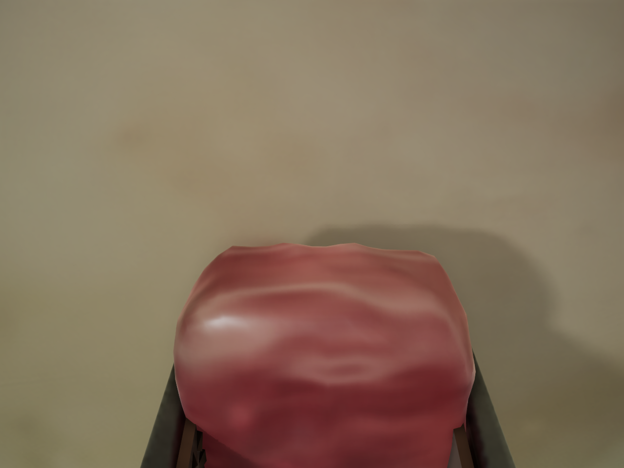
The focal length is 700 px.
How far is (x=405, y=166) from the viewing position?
0.149m

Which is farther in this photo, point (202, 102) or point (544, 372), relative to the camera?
point (544, 372)

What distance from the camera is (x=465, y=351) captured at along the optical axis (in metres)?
0.115

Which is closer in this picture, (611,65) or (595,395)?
(611,65)

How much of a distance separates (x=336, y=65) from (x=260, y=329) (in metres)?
0.056

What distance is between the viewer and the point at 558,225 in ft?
0.518

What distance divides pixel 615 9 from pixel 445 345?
0.239ft

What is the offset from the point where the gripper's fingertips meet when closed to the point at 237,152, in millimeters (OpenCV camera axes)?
(-18, -48, 0)

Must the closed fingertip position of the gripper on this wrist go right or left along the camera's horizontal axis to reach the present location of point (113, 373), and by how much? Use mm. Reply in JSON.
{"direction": "left", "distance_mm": 53}

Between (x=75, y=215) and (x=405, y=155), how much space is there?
73 mm

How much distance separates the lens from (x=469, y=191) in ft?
0.501

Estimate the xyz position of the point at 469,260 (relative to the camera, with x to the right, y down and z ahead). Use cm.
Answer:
(3.6, 0.6, 16.2)

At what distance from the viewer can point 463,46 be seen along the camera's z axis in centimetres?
13.6

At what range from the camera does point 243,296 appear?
11.2cm

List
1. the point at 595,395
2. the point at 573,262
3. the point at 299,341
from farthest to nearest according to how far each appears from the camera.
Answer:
the point at 595,395, the point at 573,262, the point at 299,341

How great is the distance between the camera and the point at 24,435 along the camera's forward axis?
19.1 centimetres

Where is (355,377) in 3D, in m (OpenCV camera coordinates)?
(0.007, 0.023, 0.114)

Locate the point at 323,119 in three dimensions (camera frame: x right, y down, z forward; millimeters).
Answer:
(2, -23, 143)

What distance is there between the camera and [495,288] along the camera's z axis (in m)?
0.167

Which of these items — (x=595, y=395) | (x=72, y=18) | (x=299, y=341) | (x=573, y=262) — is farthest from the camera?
(x=595, y=395)

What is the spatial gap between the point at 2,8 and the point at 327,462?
0.102m

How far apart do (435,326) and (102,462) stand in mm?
126

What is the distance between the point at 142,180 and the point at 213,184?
0.59 inches

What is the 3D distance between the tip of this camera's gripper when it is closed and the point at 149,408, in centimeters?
6.2

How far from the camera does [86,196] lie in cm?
15.2

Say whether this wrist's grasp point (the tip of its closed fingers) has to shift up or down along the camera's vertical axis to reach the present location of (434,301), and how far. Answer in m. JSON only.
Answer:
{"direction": "up", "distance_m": 0.020}

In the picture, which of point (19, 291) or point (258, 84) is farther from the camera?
point (19, 291)
